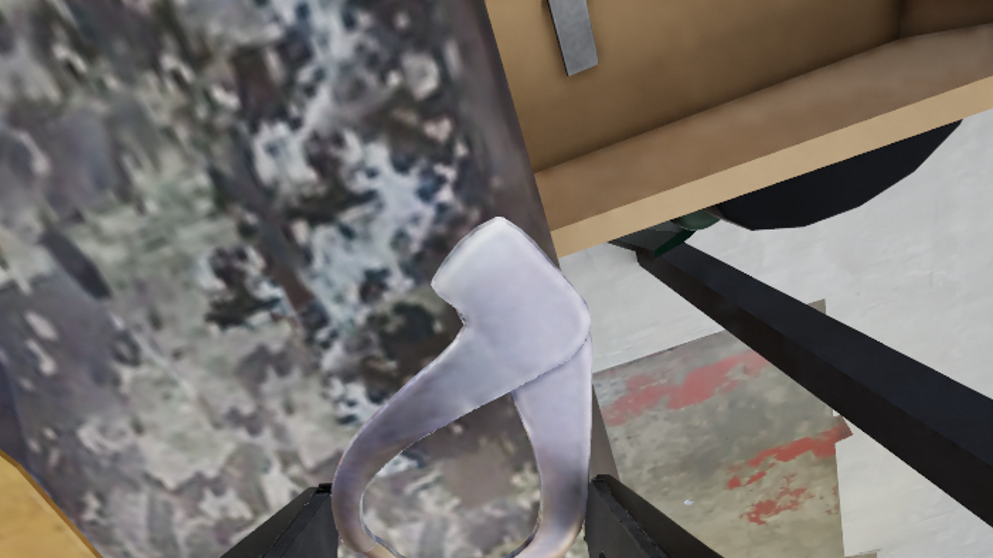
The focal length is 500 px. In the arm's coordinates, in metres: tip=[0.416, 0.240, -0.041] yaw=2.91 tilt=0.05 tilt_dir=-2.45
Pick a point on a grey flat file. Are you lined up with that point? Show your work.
Grey flat file: pixel (575, 31)
Spot straight below the gripper: (455, 414)
Gap right in the image ≈ 0.064 m
Gap up in the image ≈ 0.102 m
Image right, in the arm's axes = (cos(yaw), sin(yaw)) = (cos(2.91), sin(2.91)) = (-0.973, 0.230)
Image up, in the arm's axes = (-sin(yaw), cos(yaw)) = (-0.230, -0.973)
Move = gap right × image right + gap up × image up = 0.064 × (-0.973, 0.230) + 0.102 × (-0.230, -0.973) = (-0.086, -0.085) m
Target = tip + move = (0.416, 0.240) + (-0.086, -0.085) = (0.330, 0.155) m
Distance to move = √((-0.086)² + (-0.085)²) = 0.121 m
Lined up (within 0.02 m)? 0.121 ≥ 0.02, so no
